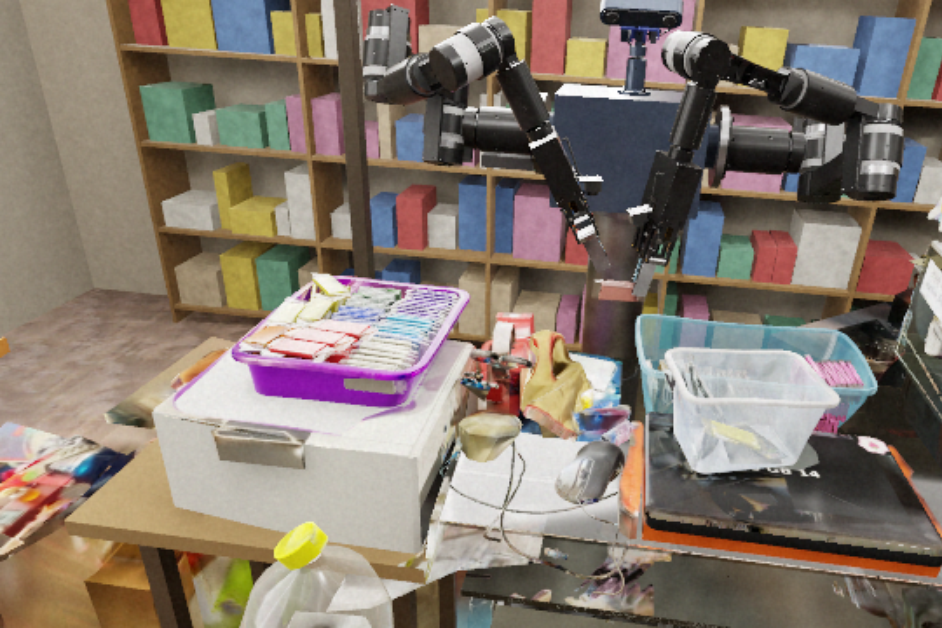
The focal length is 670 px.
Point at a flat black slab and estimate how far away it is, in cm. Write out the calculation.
Pixel: (871, 517)
Edges: (644, 468), (922, 505)
Size in pixels = sqrt((922 - 644)^2 + (505 - 468)^2) = 280 px
True size: about 34.9 cm
Distance = focal length * true size / size in pixels = 670 * 34.9 / 280 = 83.5 cm
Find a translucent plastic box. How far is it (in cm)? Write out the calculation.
Pixel: (714, 433)
Edges: (675, 412), (838, 396)
Size in pixels = sqrt((838 - 675)^2 + (412 - 396)^2) = 164 px
True size: about 20.6 cm
Distance = focal length * true size / size in pixels = 670 * 20.6 / 164 = 84.2 cm
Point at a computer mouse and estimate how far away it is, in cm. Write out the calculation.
Pixel: (595, 477)
Edges: (574, 458), (606, 486)
Size in pixels = sqrt((606 - 574)^2 + (486 - 458)^2) = 43 px
True size: about 6.0 cm
Distance = focal length * true size / size in pixels = 670 * 6.0 / 43 = 93.5 cm
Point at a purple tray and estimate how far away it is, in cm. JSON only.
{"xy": [314, 386], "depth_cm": 87.3}
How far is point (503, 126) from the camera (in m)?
1.384
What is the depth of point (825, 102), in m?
1.040
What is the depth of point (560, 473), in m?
0.904
